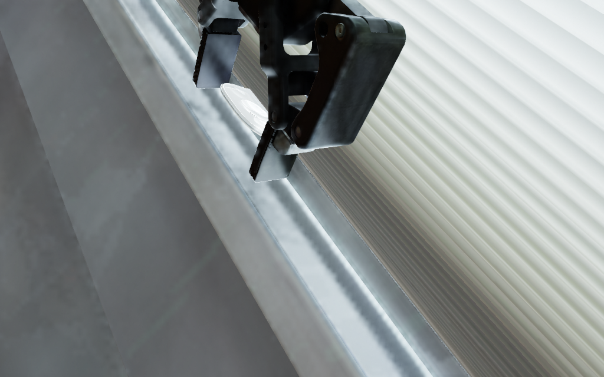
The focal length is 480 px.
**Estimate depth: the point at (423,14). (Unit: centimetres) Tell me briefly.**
25.5 centimeters, roughly.

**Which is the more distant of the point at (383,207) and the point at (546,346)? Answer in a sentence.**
The point at (383,207) lies farther out.

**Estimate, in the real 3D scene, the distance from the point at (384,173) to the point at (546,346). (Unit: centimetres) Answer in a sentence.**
I get 10.9 centimeters.

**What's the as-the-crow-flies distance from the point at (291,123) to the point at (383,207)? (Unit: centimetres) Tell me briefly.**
About 6.5 centimeters.

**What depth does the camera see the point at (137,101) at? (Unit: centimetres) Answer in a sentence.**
Its depth is about 38.9 centimeters.

